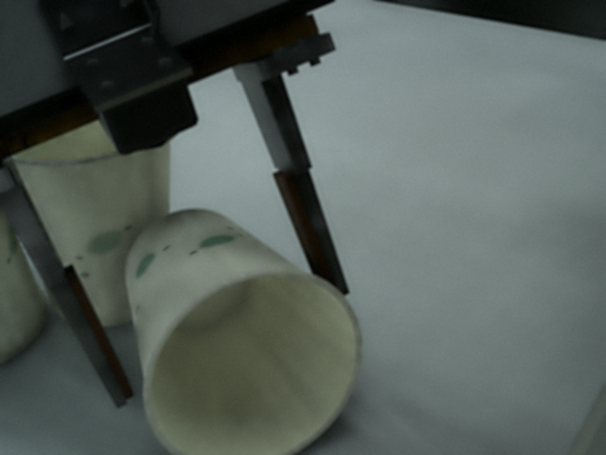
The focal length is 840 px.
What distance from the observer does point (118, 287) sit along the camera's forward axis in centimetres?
33.9

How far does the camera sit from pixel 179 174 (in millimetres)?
460

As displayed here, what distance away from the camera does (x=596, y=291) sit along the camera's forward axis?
0.361 metres

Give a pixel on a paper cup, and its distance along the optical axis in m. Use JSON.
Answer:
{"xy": [207, 362], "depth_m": 0.327}

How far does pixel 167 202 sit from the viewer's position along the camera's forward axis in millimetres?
344

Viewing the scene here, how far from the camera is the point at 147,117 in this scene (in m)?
0.221

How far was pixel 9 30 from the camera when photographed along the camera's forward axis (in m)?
0.233

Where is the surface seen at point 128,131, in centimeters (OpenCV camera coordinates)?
(-4.6, -2.5, 22.1)

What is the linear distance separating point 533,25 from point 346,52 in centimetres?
15.9

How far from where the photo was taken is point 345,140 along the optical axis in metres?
0.490

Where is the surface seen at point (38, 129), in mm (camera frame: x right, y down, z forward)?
(-81, -30, 257)

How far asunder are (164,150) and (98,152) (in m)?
0.058

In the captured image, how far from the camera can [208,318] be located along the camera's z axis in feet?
1.131

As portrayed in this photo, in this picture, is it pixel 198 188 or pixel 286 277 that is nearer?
pixel 286 277

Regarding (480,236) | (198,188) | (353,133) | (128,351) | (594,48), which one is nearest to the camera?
(128,351)

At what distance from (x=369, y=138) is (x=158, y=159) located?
195 mm

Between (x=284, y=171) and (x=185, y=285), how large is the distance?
0.054m

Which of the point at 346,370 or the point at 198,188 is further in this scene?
the point at 198,188
